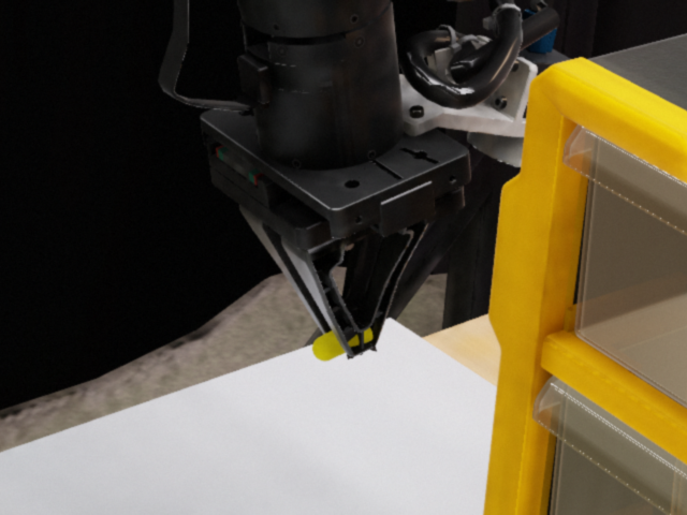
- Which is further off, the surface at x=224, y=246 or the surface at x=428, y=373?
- the surface at x=224, y=246
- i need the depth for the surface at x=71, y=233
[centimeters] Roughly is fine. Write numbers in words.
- two hundred twenty-two centimetres
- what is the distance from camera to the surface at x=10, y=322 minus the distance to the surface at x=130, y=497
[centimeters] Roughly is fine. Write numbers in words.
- one hundred sixteen centimetres
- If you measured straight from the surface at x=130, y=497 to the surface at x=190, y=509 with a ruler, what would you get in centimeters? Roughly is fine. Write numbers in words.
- three centimetres
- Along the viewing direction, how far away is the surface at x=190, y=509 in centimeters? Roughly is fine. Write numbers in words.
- one hundred five centimetres
